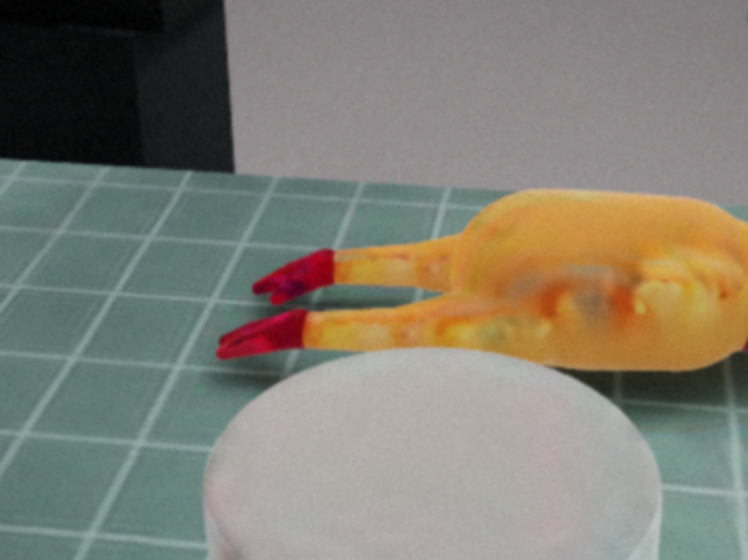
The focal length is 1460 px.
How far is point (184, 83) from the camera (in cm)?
90.5
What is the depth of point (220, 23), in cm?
95.2
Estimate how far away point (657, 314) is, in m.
0.483
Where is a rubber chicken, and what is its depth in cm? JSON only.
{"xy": [710, 293], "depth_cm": 48.4}
